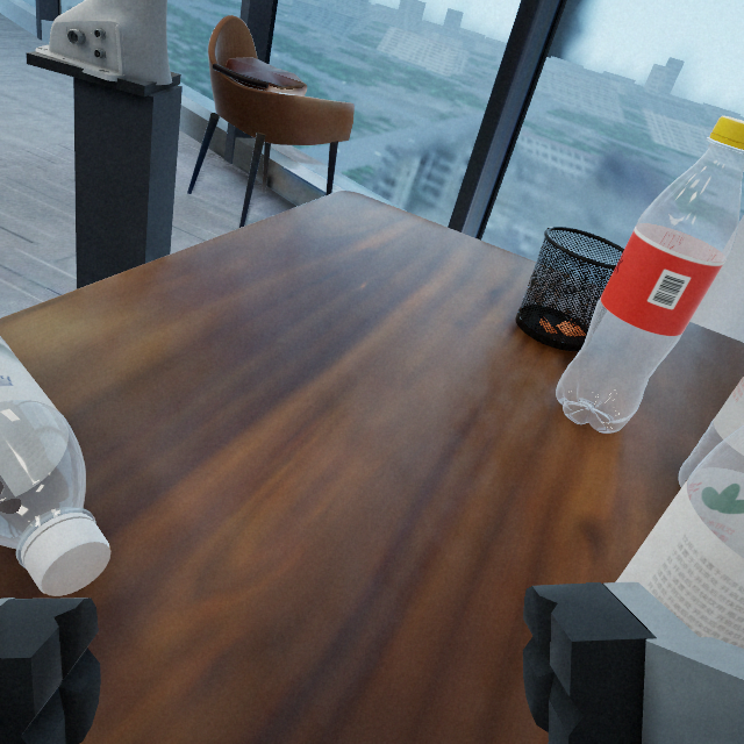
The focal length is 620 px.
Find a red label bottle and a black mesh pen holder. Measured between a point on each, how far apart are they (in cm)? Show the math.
Red label bottle: at (615, 376), depth ~ 48.0 cm
Black mesh pen holder: at (553, 338), depth ~ 63.6 cm
Gap across the image ~ 3.7 cm
Depth gap = 63.6 - 48.0 = 15.6 cm
Total distance = sqrt(gap across the image**2 + depth gap**2) = sqrt(3.7**2 + 15.6**2) = 16.0 cm
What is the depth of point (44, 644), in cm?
6.8
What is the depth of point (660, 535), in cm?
26.0
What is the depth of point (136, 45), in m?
1.047
